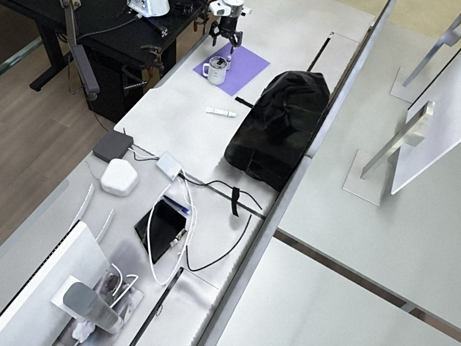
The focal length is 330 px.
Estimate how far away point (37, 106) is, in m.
2.441
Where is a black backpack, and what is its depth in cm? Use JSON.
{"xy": [298, 113], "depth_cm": 110.0}
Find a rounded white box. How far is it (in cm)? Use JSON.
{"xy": [123, 179], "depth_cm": 127.8}
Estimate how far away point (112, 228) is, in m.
1.254
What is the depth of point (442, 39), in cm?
145.8
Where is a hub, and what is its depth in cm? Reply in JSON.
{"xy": [170, 165], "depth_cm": 137.7}
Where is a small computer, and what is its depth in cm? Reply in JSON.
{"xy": [106, 151], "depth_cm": 137.1}
